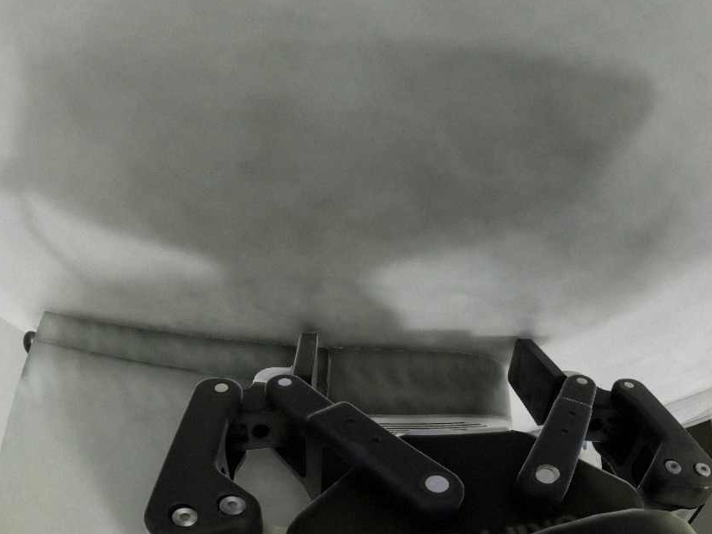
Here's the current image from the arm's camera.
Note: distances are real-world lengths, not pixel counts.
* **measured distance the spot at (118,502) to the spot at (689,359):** 14.0 inches
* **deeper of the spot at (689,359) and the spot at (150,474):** the spot at (689,359)
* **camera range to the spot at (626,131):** 2.6 inches
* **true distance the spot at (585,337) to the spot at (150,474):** 8.0 inches
